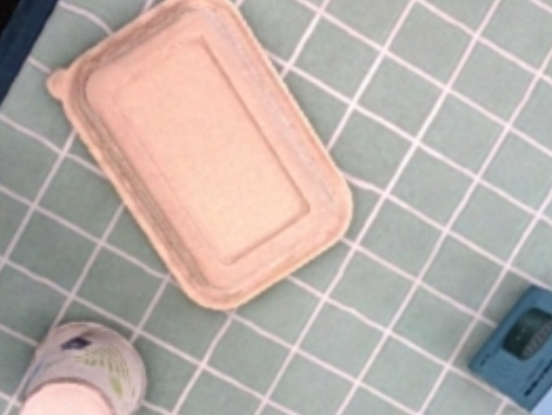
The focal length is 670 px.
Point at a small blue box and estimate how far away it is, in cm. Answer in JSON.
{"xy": [550, 336], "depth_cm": 39.6}
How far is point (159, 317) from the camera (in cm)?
43.7
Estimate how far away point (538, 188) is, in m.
0.446
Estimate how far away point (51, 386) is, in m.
0.356
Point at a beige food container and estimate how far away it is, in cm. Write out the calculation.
Pixel: (239, 140)
Opposite edges: (131, 32), (287, 265)
Size in pixels = √((287 - 131)² + (265 - 32)²) = 280 px
Real size ≈ 16.5 cm
Depth = focal length × real size / size in pixels = 670 × 16.5 / 280 = 39.5 cm
